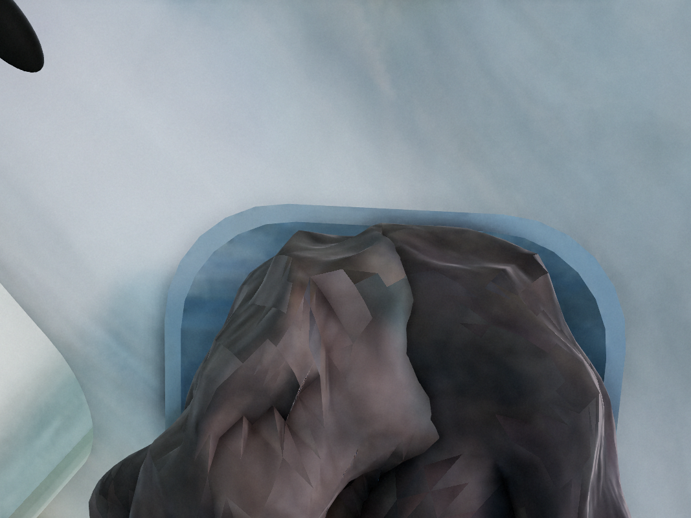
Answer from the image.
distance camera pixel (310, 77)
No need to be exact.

17 centimeters from the camera.

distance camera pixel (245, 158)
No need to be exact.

15 centimeters from the camera.

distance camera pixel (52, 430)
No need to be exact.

12 centimeters from the camera.

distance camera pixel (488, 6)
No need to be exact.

18 centimeters from the camera.

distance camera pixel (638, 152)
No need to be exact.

17 centimeters from the camera.

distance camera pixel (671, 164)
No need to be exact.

16 centimeters from the camera.

